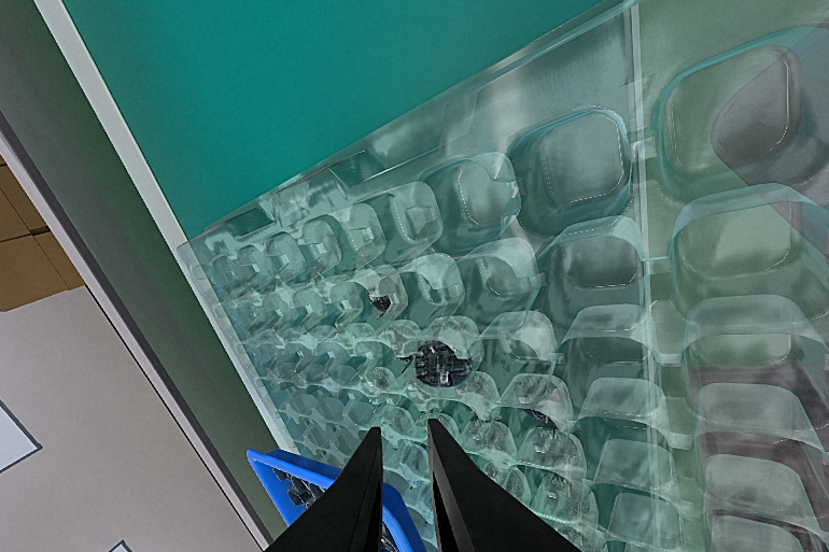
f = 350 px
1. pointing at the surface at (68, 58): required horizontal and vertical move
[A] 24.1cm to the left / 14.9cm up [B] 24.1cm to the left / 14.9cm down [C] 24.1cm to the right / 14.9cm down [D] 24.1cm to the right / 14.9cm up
A
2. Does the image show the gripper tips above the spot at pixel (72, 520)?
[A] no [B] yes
B
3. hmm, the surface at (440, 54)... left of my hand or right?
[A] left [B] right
B
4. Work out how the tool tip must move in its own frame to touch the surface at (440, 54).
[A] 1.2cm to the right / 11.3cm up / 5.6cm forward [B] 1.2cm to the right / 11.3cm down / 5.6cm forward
A
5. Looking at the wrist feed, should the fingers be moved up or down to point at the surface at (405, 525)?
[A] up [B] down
B
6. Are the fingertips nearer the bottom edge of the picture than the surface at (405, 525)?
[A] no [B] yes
A
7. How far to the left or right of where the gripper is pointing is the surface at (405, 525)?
0.4cm to the right.
